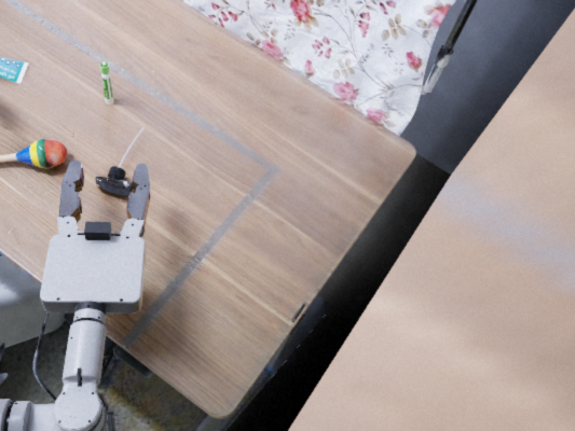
Question: I need the actual distance from the colourful maraca near (46, 151) to the black spray nozzle near (120, 191), not the on-screen one. In m, please.
Answer: 0.16 m

Question: the black spray nozzle near (120, 191) vs pixel (180, 40), which is further away
Answer: Pixel (180, 40)

Question: Guess how far pixel (114, 196) is from the lens. In m, please.
Answer: 1.23 m

